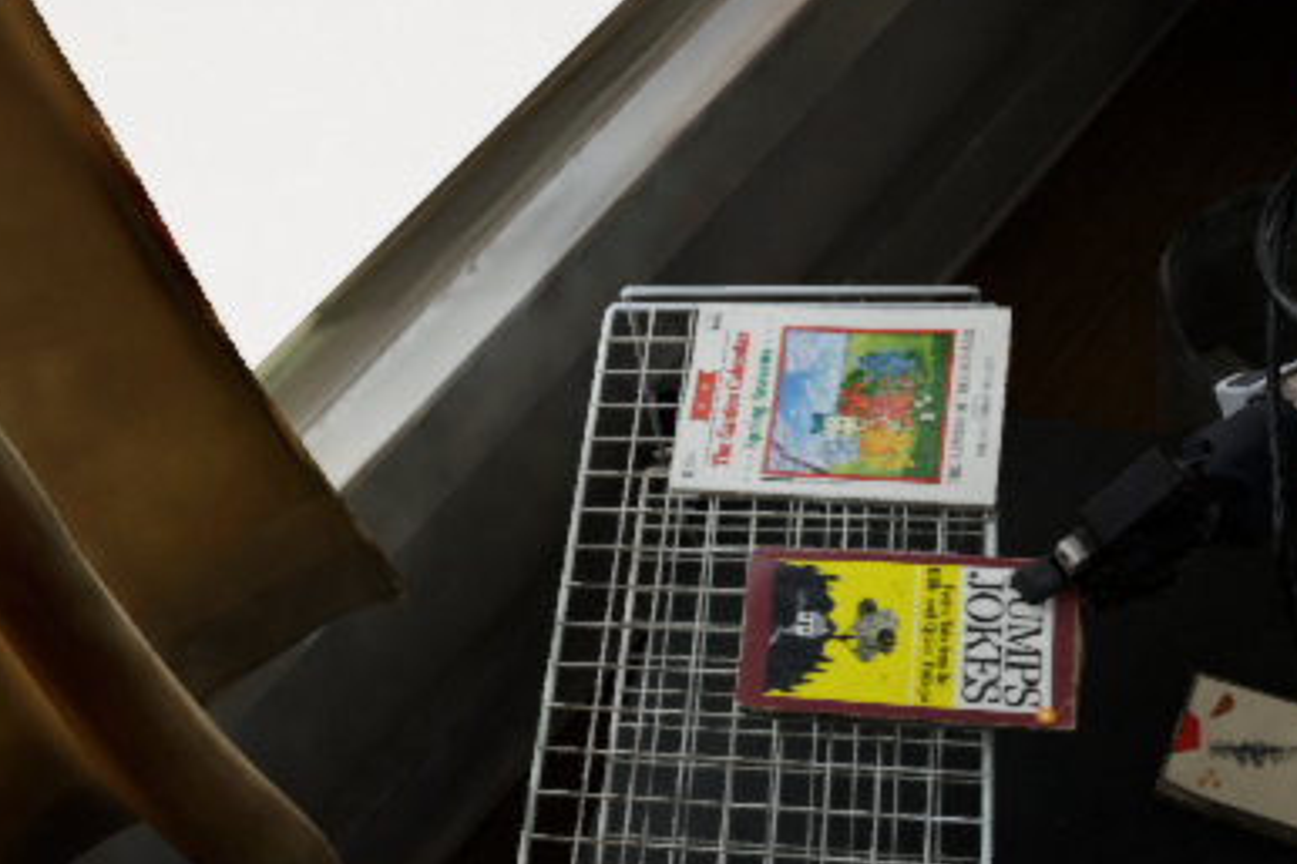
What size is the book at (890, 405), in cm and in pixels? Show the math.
True size ≈ 19.2 cm
Endpoints: (685, 393), (1004, 412)
Apparent size = √((1004 - 685)² + (412 - 393)²) = 320 px
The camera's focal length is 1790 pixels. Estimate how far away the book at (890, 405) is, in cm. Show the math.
Distance = focal length × true size / apparent size = 1790 × 19.2 / 320 = 107.4 cm
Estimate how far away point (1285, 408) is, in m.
0.977
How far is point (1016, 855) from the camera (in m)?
1.318
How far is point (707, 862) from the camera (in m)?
1.367
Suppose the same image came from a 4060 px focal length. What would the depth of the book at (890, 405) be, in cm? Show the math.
Distance = focal length × true size / apparent size = 4060 × 19.2 / 320 = 243.6 cm
